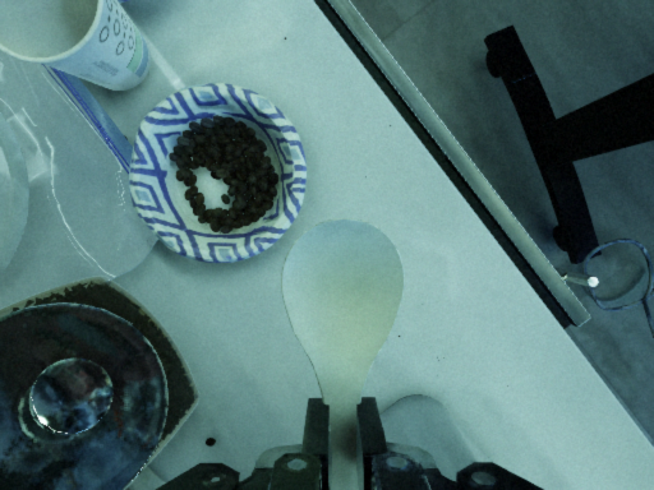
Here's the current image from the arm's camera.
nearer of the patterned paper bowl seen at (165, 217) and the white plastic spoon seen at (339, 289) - The white plastic spoon
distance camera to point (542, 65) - 123.8cm
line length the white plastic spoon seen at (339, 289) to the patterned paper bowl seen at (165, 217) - 29.5cm
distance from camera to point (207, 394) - 42.9cm
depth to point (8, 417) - 25.0cm
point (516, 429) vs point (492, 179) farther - Point (492, 179)
